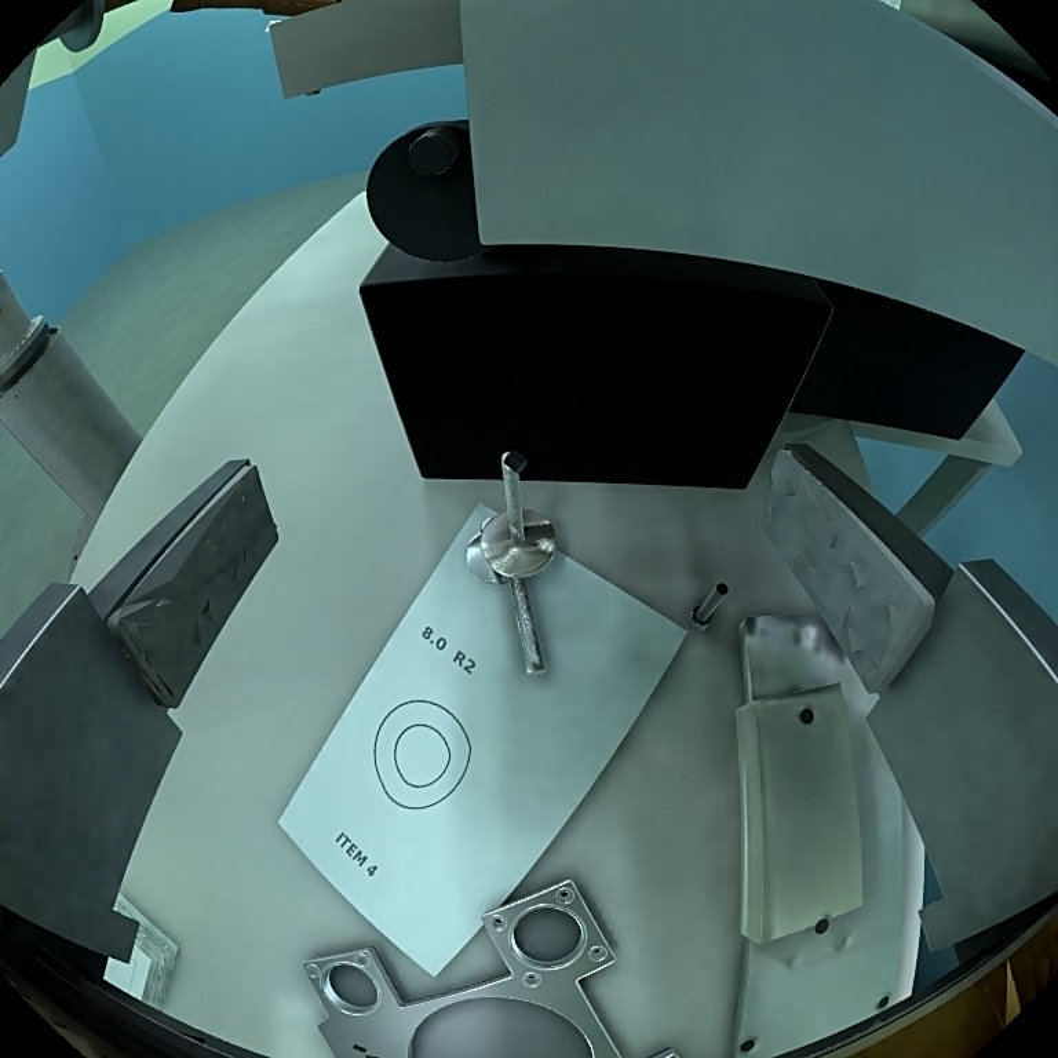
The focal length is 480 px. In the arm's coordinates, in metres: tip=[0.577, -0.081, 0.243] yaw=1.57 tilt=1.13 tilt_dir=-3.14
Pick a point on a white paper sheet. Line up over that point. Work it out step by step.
White paper sheet: at (477, 805)
Spot straight below the gripper: (533, 700)
Offset right in the image ≈ -0.027 m
Offset up in the image ≈ -0.049 m
Image right, in the arm's axes = (cos(yaw), sin(yaw)) = (cos(1.57), sin(1.57)) = (0.001, 1.000)
Image up, in the arm's axes = (-sin(yaw), cos(yaw)) = (-1.000, 0.001)
Move = offset right × image right + offset up × image up = -0.027 × (0.001, 1.000) + (-0.049) × (-1.000, 0.001) = (0.049, -0.027) m
Goal = tip + move = (0.577, -0.081) + (0.049, -0.027) = (0.626, -0.108) m
Distance to move = √(0.049² + (-0.027)²) = 0.056 m
Lined up before the move (within 0.02 m)? 0.056 ≥ 0.02, so no
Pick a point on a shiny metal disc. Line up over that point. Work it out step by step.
Shiny metal disc: at (517, 537)
Spot straight below the gripper: (533, 700)
Offset right in the image ≈ -0.005 m
Offset up in the image ≈ 0.064 m
Image right, in the arm's axes = (cos(yaw), sin(yaw)) = (cos(1.57), sin(1.57)) = (0.001, 1.000)
Image up, in the arm's axes = (-sin(yaw), cos(yaw)) = (-1.000, 0.001)
Move = offset right × image right + offset up × image up = -0.005 × (0.001, 1.000) + 0.064 × (-1.000, 0.001) = (-0.064, -0.005) m
Goal = tip + move = (0.577, -0.081) + (-0.064, -0.005) = (0.513, -0.086) m
Distance to move = √((-0.064)² + (-0.005)²) = 0.064 m
Lined up before the move (within 0.02 m)? 0.064 ≥ 0.02, so no
